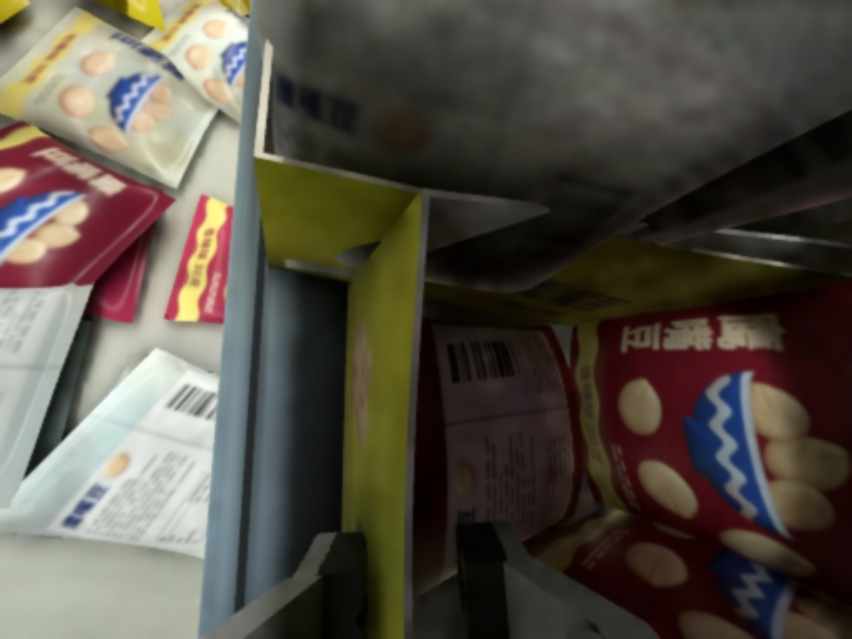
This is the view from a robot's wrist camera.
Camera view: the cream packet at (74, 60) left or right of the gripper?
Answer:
Left.
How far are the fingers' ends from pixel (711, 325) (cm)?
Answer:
13.7 centimeters.
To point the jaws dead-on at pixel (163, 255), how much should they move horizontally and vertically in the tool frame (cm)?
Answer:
Left: 19.8 centimeters, up: 13.3 centimeters.
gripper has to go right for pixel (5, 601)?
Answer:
No.
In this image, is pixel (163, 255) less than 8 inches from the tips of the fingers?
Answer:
No.
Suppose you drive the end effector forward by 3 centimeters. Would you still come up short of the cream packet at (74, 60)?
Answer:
Yes.
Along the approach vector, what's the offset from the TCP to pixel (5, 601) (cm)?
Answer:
9.9 centimeters.
